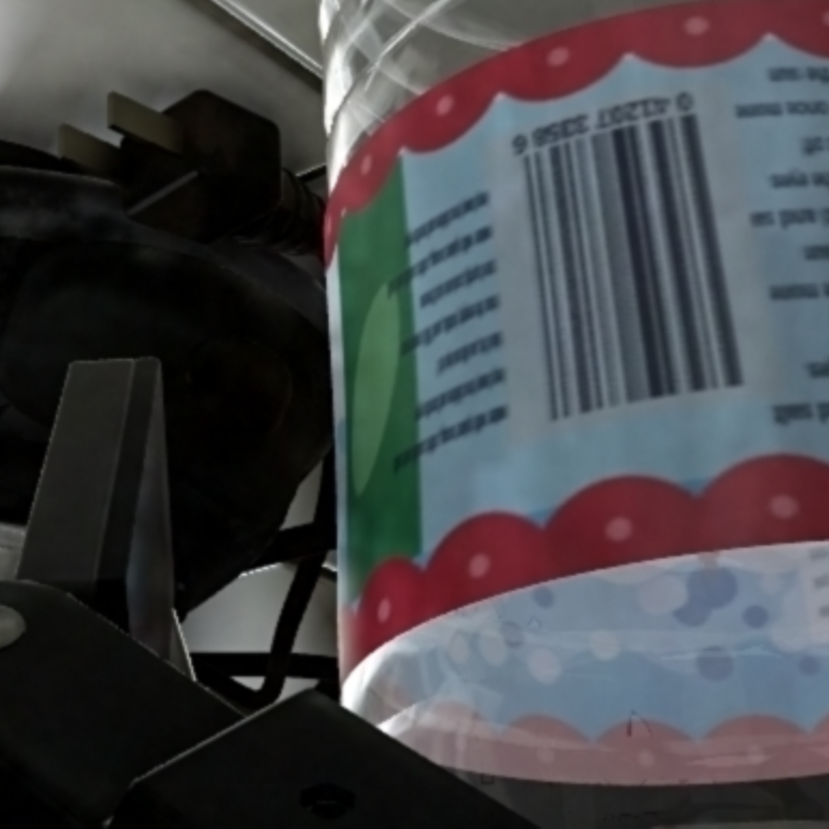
### How far ahead of the fingertips is point [41, 256], measured along the gripper's pointing direction? Tell me briefly.
Around 14.2 cm forward.

### With a tolerance of 4.2 cm, is the gripper pointed at point [41, 256]?
No.

### Along the direction of approach, how far does point [308, 78] lie ahead of the tips? Tell me briefly.
Something like 15.5 cm.

